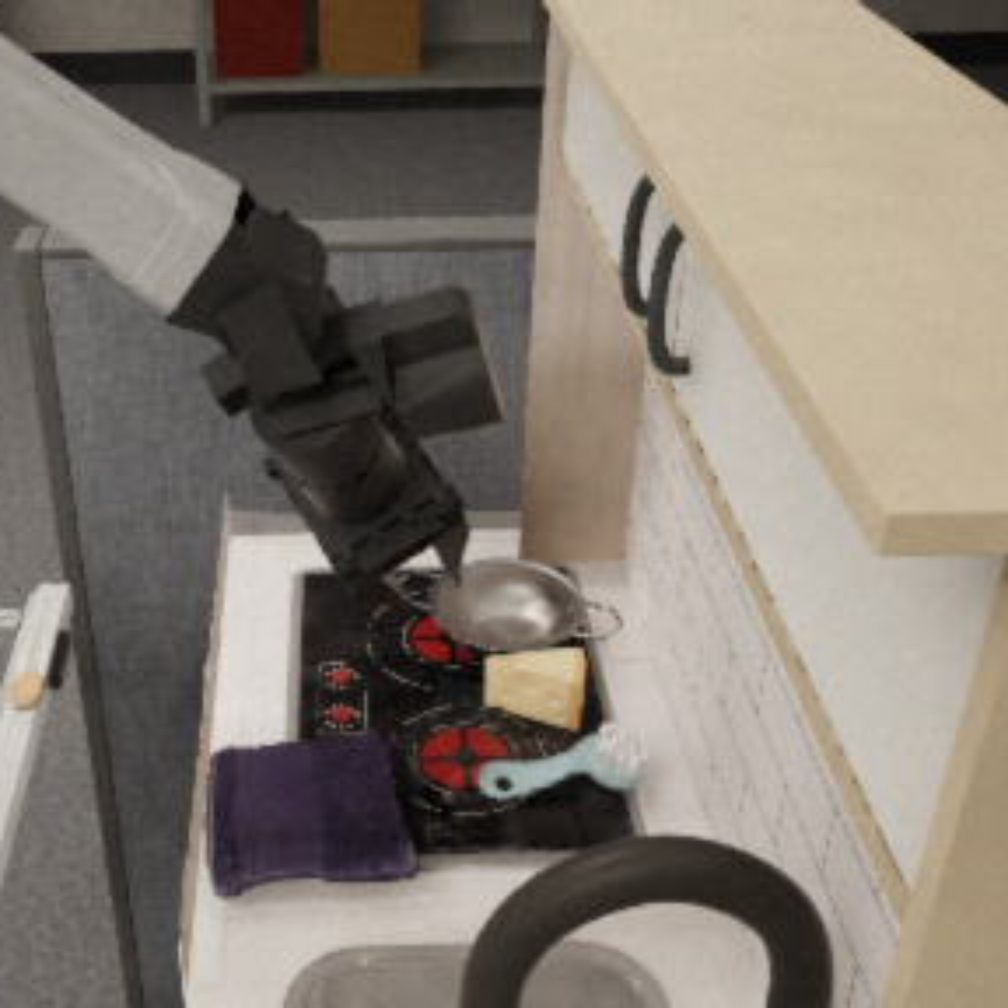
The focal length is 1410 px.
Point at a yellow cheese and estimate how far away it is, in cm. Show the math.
Pixel: (547, 684)
Endpoints: (486, 689), (583, 689)
Size in pixels = 583 − 486 = 97 px
Actual size ≈ 5.9 cm
Distance from the camera = focal length × actual size ÷ size in pixels = 1410 × 5.9 ÷ 97 = 85.8 cm
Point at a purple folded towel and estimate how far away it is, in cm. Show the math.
Pixel: (274, 813)
Endpoints: (203, 825), (398, 804)
Size in pixels = √((398 − 203)² + (825 − 804)²) = 196 px
Actual size ≈ 10.5 cm
Distance from the camera = focal length × actual size ÷ size in pixels = 1410 × 10.5 ÷ 196 = 75.5 cm
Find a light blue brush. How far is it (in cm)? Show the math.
Pixel: (621, 757)
Endpoints: (493, 797), (646, 745)
Size in pixels = √((646 − 493)² + (797 − 745)²) = 162 px
Actual size ≈ 9.1 cm
Distance from the camera = focal length × actual size ÷ size in pixels = 1410 × 9.1 ÷ 162 = 79.2 cm
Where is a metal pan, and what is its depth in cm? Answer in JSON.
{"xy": [488, 617], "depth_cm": 91.9}
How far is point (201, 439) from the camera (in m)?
1.068
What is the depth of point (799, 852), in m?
0.616
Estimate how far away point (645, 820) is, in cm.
76.9
